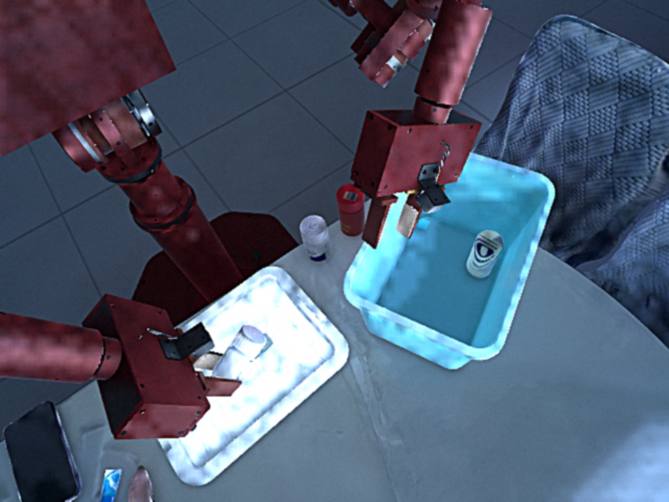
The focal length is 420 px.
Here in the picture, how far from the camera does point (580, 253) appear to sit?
1.064 metres

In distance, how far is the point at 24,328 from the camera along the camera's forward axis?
31.4 centimetres

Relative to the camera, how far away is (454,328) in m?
0.691

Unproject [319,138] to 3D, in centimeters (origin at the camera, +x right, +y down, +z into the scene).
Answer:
(-7.1, -52.7, 196.8)

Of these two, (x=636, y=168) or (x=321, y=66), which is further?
(x=321, y=66)

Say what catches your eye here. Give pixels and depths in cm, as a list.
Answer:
- dark phone (55,464): 62.9 cm
- red bottle (347,222): 75.4 cm
- white bottle (248,336): 47.8 cm
- blue tube (109,485): 61.4 cm

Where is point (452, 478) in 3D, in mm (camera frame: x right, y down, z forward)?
(165, 318, 587)

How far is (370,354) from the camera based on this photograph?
684 mm

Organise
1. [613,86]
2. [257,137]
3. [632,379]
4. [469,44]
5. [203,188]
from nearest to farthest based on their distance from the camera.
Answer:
1. [469,44]
2. [632,379]
3. [613,86]
4. [203,188]
5. [257,137]

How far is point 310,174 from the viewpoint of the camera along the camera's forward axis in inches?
73.39

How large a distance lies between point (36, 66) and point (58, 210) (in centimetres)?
157.4

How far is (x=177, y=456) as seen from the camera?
2.013 ft

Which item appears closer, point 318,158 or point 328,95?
point 318,158

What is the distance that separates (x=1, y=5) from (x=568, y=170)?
1096mm

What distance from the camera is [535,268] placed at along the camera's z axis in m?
0.735

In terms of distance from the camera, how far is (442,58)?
15.19 inches

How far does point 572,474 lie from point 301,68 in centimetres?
215.5

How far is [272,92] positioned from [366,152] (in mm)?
1917
